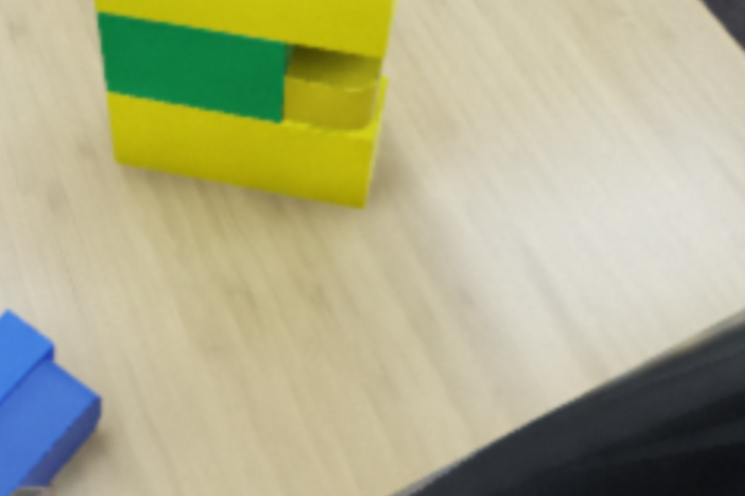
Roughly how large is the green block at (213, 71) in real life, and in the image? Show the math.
Actual span ≈ 6.3 cm
Opposite edges: (101, 52), (283, 83)
Apparent span = √((283 − 101)² + (83 − 52)²) = 185 px
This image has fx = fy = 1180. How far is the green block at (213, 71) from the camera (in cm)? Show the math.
Distance = focal length × actual span ÷ apparent span = 1180 × 6.3 ÷ 185 = 40.2 cm
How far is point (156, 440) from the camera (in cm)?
37.5
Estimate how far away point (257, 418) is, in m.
0.38
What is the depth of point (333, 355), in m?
0.39
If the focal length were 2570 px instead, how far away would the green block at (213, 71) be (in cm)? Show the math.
Distance = focal length × actual span ÷ apparent span = 2570 × 6.3 ÷ 185 = 87.5 cm
